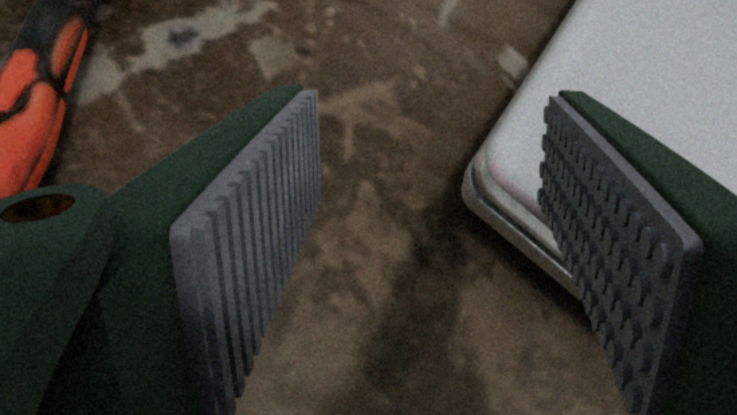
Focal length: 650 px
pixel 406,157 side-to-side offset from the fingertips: 0.6 cm to the left
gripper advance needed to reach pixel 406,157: 5.6 cm
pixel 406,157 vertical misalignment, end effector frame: 1.8 cm down
